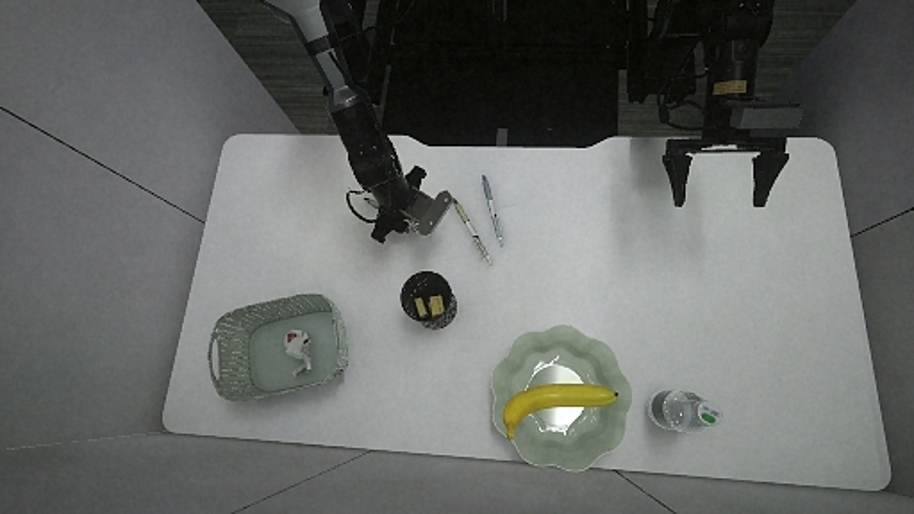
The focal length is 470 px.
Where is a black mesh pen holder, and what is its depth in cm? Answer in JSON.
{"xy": [434, 281], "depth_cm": 81.1}
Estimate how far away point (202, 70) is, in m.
0.93
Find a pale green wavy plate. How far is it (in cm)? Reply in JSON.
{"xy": [568, 450], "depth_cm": 73.1}
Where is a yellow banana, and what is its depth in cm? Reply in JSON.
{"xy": [568, 391], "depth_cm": 74.0}
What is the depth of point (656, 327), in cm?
79.4
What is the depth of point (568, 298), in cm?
82.2
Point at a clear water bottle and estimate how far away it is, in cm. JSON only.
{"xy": [681, 406], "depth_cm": 63.2}
